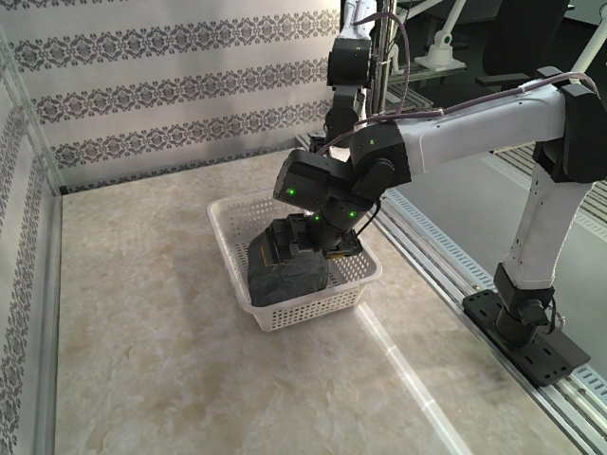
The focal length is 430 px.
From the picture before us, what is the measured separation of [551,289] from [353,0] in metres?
0.66

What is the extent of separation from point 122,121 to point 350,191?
88.5cm

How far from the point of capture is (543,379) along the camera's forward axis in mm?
689

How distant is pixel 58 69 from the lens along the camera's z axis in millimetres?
1059

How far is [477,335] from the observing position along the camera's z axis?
790mm

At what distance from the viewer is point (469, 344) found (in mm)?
769

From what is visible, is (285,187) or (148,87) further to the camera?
(148,87)

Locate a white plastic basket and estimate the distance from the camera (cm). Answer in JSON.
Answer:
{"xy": [261, 314], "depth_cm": 69.4}

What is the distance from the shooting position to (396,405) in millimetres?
679

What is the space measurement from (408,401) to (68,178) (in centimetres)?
107.4

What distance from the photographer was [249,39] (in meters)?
1.20

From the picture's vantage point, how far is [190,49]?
3.790 ft

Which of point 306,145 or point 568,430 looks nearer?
point 568,430

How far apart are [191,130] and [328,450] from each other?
0.98m

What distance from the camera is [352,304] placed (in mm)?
825

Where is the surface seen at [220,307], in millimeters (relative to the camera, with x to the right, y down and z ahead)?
(-162, 157, 840)

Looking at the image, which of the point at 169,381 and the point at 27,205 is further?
the point at 27,205

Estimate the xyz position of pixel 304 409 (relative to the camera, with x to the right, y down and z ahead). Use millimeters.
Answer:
(2, 285, 674)
